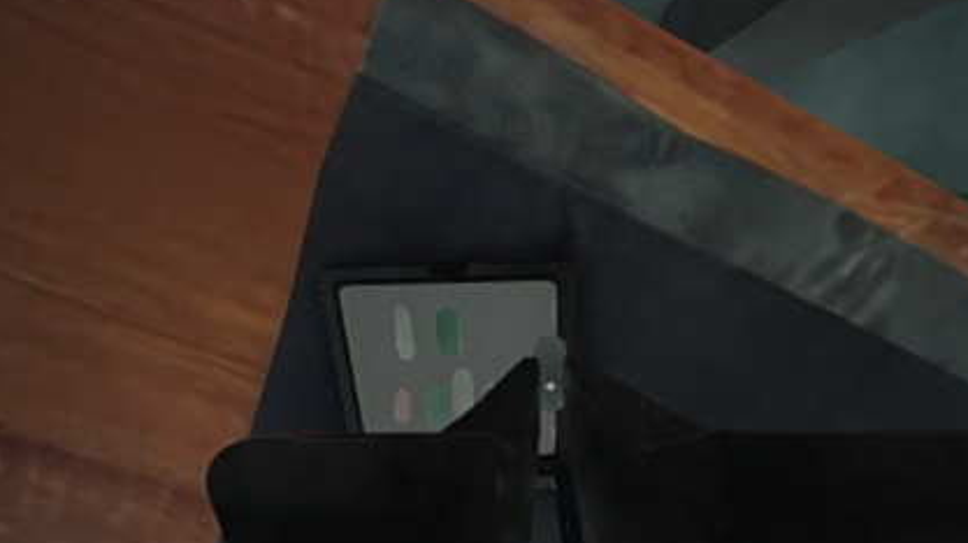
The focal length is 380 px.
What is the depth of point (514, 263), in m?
0.136
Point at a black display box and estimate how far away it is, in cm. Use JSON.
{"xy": [516, 305], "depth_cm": 14.0}
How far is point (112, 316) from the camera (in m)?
0.155
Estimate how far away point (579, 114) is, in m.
0.129
